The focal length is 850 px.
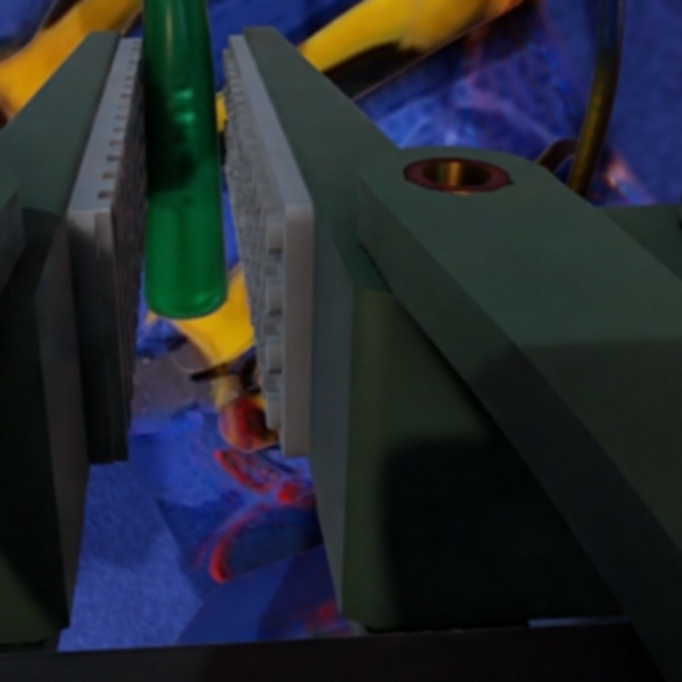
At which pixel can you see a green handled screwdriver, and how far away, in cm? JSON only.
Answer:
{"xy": [186, 245], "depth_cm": 12.1}

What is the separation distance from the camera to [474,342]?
0.04 meters

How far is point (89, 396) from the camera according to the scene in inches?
2.52

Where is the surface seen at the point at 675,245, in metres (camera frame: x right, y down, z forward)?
(0.019, -0.006, 0.053)

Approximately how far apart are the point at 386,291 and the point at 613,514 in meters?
0.02

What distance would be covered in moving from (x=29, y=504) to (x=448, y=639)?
31 millimetres

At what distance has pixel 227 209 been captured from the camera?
0.635 feet

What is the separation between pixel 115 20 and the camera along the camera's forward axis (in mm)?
170

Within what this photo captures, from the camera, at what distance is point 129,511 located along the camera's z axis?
0.27 metres

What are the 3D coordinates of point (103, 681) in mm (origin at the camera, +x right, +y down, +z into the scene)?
(-7, 9, 26)

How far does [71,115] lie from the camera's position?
0.07 meters

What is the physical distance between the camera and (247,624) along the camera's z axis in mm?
215

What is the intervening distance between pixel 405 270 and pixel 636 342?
0.50 inches

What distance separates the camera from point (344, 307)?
0.165ft

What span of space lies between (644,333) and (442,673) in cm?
1.5
